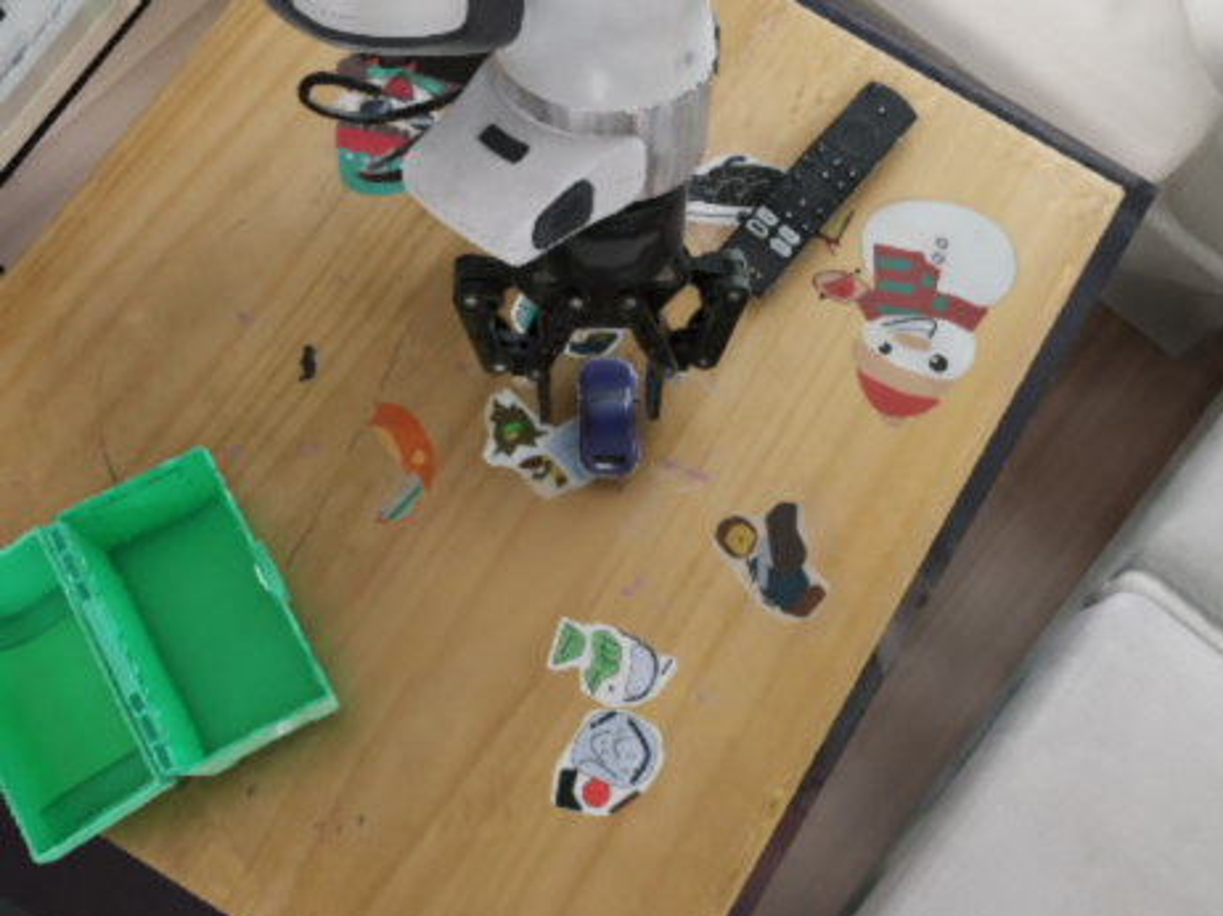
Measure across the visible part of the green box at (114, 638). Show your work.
Physical span ≈ 13.4 cm
Edges: (53, 523), (187, 775)
Apparent span = sqrt((187 - 53)^2 + (775 - 523)^2) = 285 px
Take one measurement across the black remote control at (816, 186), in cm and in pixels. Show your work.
Physical span ≈ 3.7 cm
Edges: (791, 164), (839, 206)
Apparent span = sqrt((839 - 791)^2 + (206 - 164)^2) = 64 px
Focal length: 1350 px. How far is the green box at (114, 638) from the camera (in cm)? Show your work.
Depth = focal length * physical span / apparent span = 1350 * 13.4 / 285 = 63.5 cm
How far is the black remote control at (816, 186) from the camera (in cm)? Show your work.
Depth = focal length * physical span / apparent span = 1350 * 3.7 / 64 = 78.0 cm
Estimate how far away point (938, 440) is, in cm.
75.4
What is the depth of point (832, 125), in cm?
78.4
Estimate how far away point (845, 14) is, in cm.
142.8
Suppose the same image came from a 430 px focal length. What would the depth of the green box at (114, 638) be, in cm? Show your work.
Depth = focal length * physical span / apparent span = 430 * 13.4 / 285 = 20.2 cm
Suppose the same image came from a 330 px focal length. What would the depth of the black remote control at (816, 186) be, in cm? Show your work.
Depth = focal length * physical span / apparent span = 330 * 3.7 / 64 = 19.1 cm
